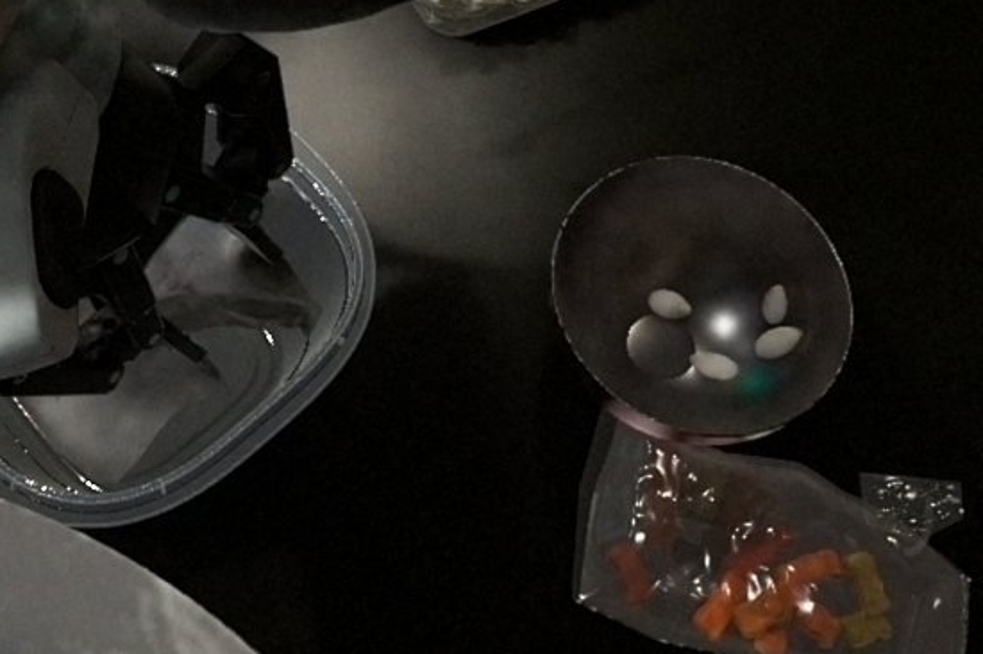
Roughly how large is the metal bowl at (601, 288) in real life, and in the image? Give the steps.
Real span ≈ 12.1 cm
Edges: (549, 301), (852, 301)
Span in the image = 852 - 549 = 303 px
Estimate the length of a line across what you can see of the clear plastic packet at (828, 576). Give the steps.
Real span ≈ 15.3 cm
Edges: (577, 524), (968, 606)
Span in the image = sqrt((968 - 577)^2 + (606 - 524)^2) = 400 px
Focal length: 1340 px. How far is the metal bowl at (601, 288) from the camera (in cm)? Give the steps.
Distance from the camera = focal length * real span / span in the image = 1340 * 12.1 / 303 = 53.5 cm
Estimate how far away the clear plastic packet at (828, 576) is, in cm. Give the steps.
Distance from the camera = focal length * real span / span in the image = 1340 * 15.3 / 400 = 51.3 cm
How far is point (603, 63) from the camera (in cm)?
64.7
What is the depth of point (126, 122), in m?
0.359
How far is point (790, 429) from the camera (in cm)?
57.0
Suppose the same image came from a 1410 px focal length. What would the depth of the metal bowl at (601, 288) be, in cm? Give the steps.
Distance from the camera = focal length * real span / span in the image = 1410 * 12.1 / 303 = 56.3 cm
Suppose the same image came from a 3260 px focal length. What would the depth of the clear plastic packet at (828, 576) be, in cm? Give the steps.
Distance from the camera = focal length * real span / span in the image = 3260 * 15.3 / 400 = 124.7 cm
